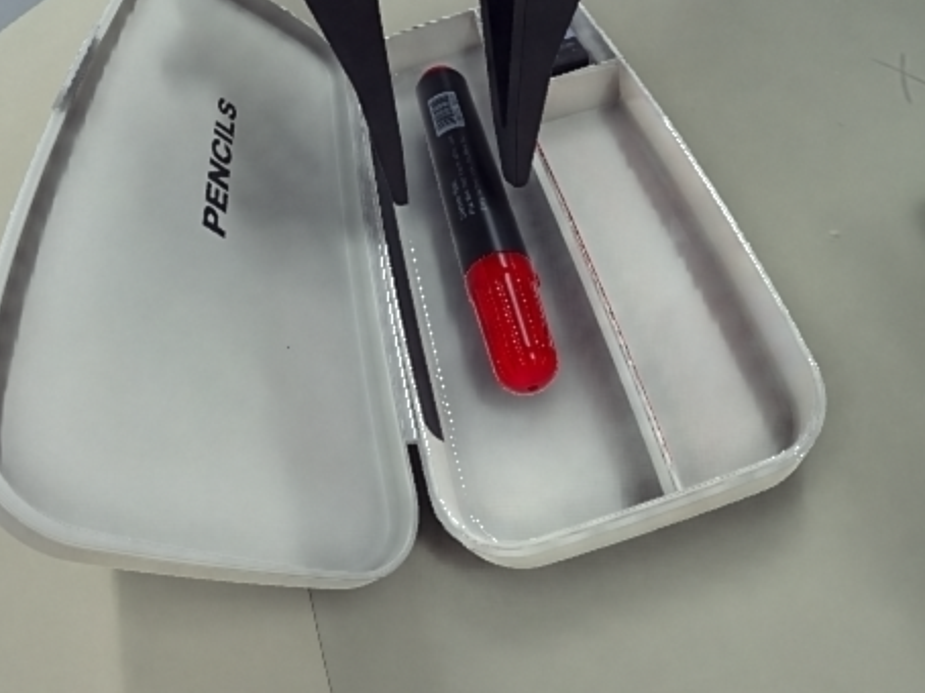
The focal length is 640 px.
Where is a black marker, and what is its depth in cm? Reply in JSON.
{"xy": [465, 168], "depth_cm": 17.1}
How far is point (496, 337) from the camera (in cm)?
14.7
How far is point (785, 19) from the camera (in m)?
0.215
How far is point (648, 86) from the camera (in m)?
0.205
